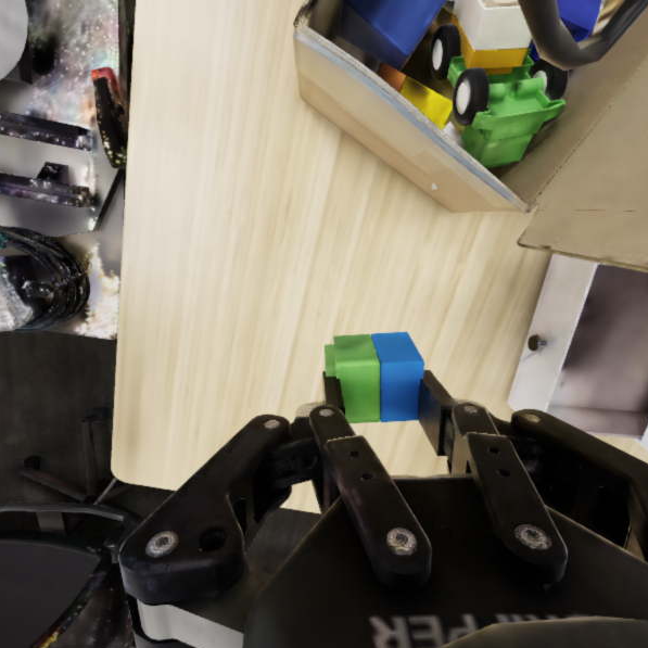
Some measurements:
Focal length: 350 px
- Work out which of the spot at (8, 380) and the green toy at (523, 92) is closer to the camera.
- the green toy at (523, 92)
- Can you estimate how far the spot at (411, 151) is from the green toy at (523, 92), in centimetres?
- approximately 7.1 centimetres
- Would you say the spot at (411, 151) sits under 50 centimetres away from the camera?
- yes
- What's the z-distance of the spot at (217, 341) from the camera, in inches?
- approximately 13.2 inches
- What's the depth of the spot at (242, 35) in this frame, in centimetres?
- approximately 25.6 centimetres
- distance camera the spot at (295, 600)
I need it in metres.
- approximately 0.062 metres
